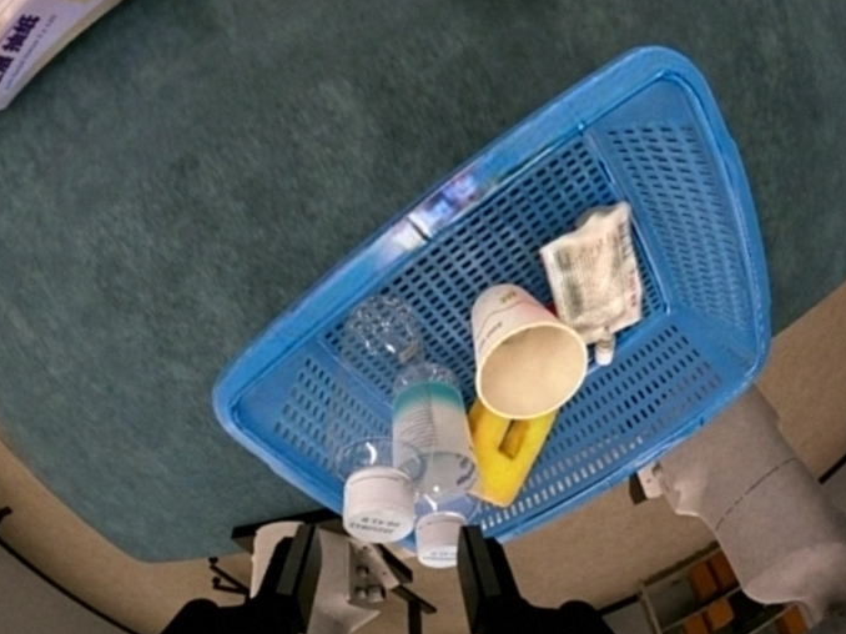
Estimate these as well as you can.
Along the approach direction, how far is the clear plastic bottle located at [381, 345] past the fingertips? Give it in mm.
105
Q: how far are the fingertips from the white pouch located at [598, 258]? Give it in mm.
225
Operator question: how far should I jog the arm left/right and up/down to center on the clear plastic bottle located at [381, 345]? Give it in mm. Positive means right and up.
-5, 51
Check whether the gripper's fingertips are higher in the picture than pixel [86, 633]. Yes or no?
Yes.
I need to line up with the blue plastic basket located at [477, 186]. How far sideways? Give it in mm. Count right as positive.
37
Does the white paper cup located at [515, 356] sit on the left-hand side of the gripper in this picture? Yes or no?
No.
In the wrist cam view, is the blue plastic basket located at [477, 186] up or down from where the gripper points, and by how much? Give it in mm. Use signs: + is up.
132
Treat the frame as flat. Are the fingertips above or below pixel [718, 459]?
Below.
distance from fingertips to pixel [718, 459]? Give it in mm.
318
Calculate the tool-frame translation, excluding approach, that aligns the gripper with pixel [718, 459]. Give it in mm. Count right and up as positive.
290, -61
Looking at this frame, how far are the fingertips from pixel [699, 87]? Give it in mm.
251
